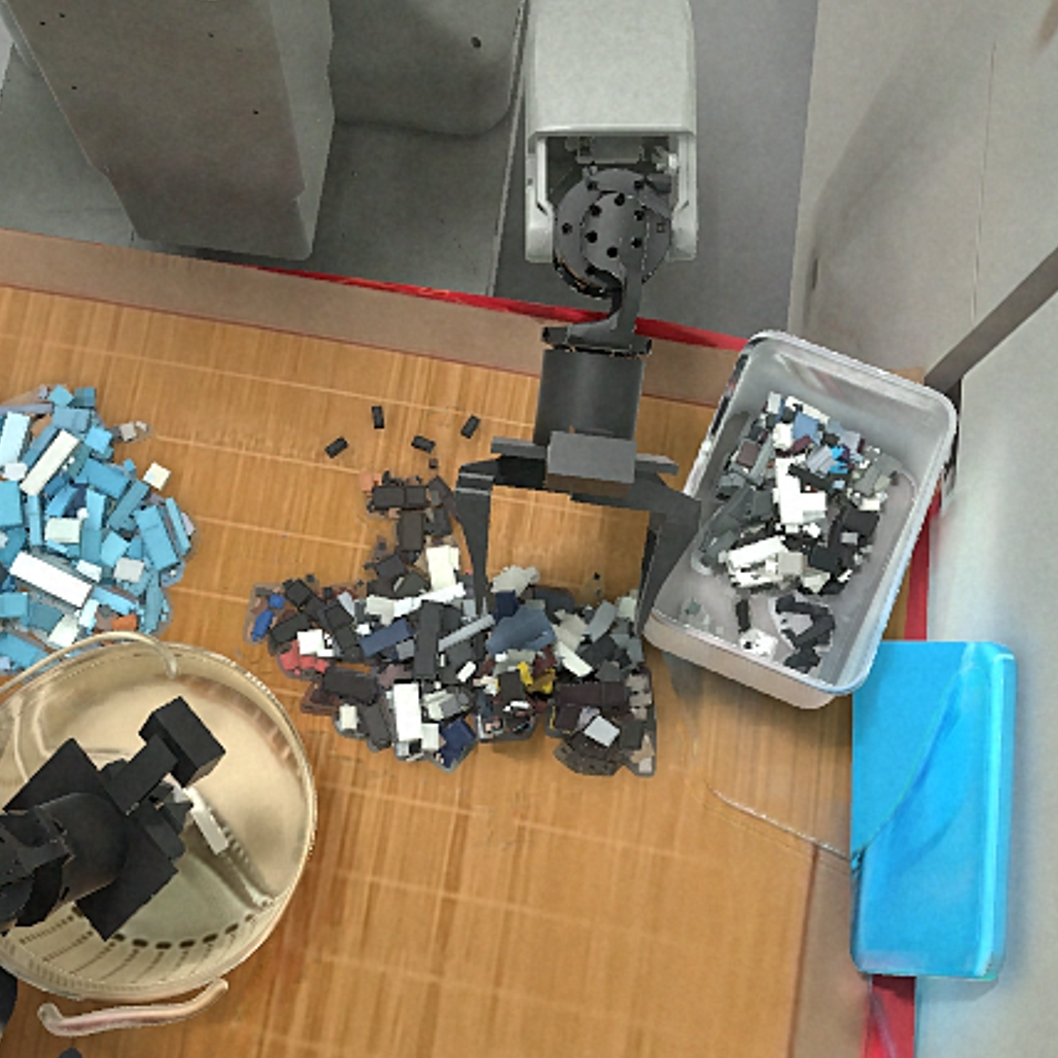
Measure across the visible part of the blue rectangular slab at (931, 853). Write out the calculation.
Real span ~ 21.2 cm
Opposite edges: (929, 976), (936, 642)
Apparent span = sqrt((936 - 929)**2 + (976 - 642)**2) = 334 px
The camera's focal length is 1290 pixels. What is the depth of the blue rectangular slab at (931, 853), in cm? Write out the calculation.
Depth = focal length * real span / apparent span = 1290 * 21.2 / 334 = 81.9 cm
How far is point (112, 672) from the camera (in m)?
0.91
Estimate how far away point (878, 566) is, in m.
0.95
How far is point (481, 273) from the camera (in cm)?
123.1
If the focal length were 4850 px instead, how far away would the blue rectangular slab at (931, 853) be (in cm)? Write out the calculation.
Depth = focal length * real span / apparent span = 4850 * 21.2 / 334 = 307.8 cm
